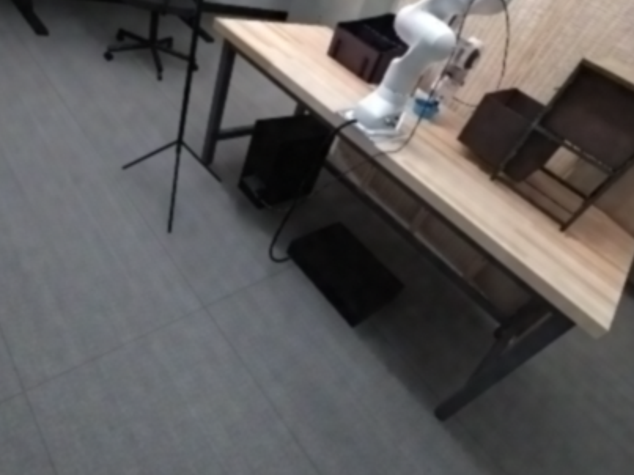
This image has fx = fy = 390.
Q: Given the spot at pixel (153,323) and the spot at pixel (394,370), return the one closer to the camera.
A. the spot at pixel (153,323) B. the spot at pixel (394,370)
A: A.
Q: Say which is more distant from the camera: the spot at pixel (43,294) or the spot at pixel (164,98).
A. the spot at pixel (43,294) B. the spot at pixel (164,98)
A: B.
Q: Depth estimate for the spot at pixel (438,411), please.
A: 5ft
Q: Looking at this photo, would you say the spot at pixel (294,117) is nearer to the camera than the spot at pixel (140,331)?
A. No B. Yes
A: A.
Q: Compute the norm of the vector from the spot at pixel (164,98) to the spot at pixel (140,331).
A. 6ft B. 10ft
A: A.
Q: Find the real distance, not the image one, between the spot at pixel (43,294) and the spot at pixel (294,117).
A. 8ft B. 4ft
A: B.
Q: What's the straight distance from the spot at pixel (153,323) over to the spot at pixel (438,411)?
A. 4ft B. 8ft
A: A.
